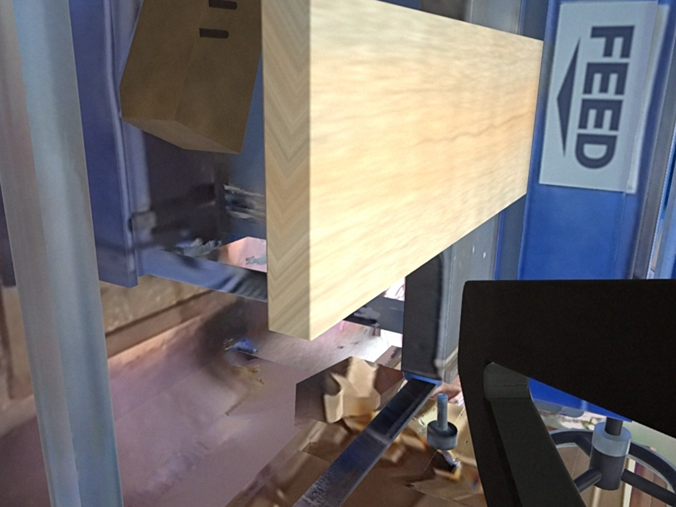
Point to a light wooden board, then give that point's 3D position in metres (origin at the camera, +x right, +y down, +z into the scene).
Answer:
(382, 182), at (0.024, -0.038, 0.325)

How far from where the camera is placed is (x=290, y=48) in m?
0.250

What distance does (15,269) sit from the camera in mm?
186

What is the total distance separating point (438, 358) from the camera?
1.915 ft

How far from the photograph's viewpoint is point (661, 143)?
1.883 feet

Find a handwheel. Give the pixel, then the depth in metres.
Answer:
[604,470], 0.690 metres

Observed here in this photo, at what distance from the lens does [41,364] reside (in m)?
0.193

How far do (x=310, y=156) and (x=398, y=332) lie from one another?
544 mm

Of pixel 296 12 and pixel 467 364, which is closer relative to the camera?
pixel 467 364

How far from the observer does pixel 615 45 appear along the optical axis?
57.3 cm

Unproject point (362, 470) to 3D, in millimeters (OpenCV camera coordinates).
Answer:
(18, 167, 454)

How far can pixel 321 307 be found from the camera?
0.939ft

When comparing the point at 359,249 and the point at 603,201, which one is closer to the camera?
the point at 359,249

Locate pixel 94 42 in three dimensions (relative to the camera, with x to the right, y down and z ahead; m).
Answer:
(-0.334, -0.289, 0.818)

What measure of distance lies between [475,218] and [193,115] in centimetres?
49.8

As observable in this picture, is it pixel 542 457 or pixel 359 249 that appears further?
pixel 359 249

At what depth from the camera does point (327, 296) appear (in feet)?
0.953

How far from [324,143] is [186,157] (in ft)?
2.632
